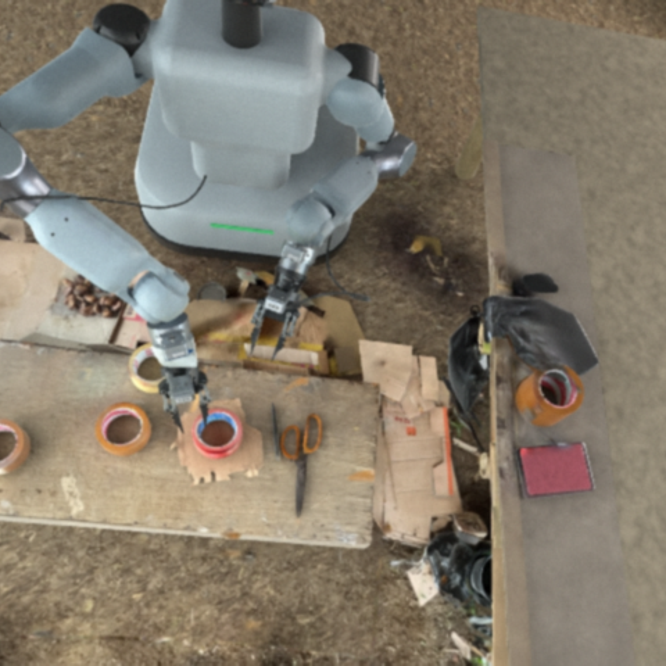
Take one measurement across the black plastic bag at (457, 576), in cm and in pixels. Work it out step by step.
True span ≈ 16.9 cm
Edges: (442, 533), (466, 600)
Span in pixels = sqrt((466 - 442)^2 + (600 - 533)^2) = 71 px
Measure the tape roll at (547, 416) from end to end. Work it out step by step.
True span ≈ 12.7 cm
Edges: (523, 414), (576, 374)
Span in pixels = sqrt((576 - 523)^2 + (414 - 374)^2) = 66 px
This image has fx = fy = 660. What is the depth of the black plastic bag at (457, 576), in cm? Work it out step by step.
Depth = focal length * true span / span in pixels = 660 * 16.9 / 71 = 157.1 cm
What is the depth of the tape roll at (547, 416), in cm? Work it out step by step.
Depth = focal length * true span / span in pixels = 660 * 12.7 / 66 = 127.0 cm
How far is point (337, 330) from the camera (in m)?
1.892
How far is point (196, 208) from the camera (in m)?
1.656
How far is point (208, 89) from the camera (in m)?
1.187
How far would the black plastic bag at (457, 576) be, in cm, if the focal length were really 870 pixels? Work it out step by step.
Depth = focal length * true span / span in pixels = 870 * 16.9 / 71 = 207.1 cm
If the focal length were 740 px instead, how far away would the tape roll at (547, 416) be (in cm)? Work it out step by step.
Depth = focal length * true span / span in pixels = 740 * 12.7 / 66 = 142.4 cm
